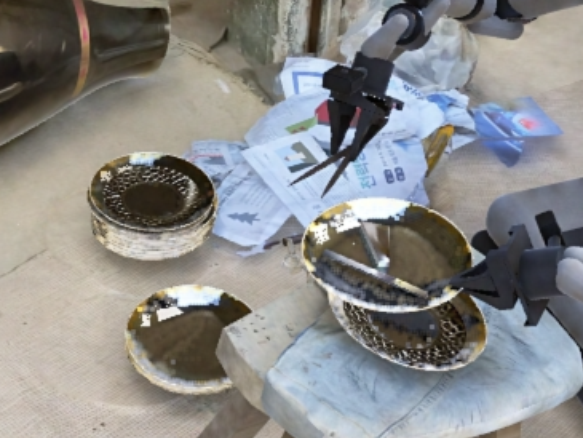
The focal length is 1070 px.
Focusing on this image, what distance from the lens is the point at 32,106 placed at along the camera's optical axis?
1.916m

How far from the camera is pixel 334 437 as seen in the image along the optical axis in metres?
1.182

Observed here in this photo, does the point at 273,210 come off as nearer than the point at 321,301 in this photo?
No

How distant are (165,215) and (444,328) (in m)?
0.630

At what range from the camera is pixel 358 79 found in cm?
138.3

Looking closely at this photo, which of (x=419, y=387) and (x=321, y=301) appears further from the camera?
(x=321, y=301)

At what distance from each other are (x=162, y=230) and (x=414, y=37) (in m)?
0.581

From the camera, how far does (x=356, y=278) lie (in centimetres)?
128.1

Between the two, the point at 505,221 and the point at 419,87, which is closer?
the point at 505,221

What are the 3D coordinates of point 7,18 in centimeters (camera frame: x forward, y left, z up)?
(179.3, 46.9, 33.2)

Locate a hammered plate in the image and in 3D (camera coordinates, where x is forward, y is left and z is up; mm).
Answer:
(171,187), at (1865, 206, 54)

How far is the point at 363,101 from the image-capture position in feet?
4.727

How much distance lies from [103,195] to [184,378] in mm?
390

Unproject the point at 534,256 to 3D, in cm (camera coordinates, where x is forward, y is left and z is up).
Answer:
(118.2, -26.9, -4.2)

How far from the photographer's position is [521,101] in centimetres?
223.7

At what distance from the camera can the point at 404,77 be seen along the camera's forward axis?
7.212 feet

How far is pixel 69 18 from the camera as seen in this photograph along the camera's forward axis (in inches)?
75.52

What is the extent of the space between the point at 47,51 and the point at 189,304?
533mm
